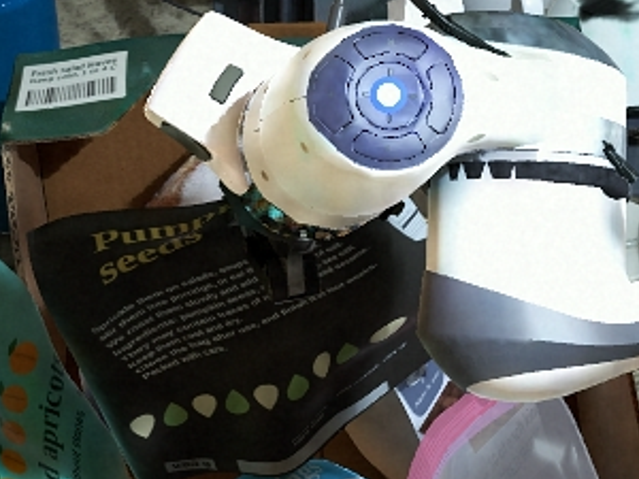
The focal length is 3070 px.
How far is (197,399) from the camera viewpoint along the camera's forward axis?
1.85 m

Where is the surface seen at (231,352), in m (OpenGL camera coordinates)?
(-0.052, -0.067, -1.824)

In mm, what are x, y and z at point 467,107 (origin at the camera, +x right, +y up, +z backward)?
(68, 61, -1419)

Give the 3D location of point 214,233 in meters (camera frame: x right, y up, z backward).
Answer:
(-0.061, 0.004, -1.779)

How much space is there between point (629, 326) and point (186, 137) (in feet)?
0.83

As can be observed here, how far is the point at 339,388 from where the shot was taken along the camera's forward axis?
1.88 m

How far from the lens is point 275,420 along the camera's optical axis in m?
1.86

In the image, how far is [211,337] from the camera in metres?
1.82

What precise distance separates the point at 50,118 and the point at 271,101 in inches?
26.09

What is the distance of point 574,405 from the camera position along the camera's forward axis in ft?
7.49

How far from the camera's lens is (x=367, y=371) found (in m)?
1.89

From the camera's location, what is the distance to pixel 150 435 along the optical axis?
1.87 m

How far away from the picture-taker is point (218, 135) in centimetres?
153.8

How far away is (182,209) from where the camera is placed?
172.4 centimetres
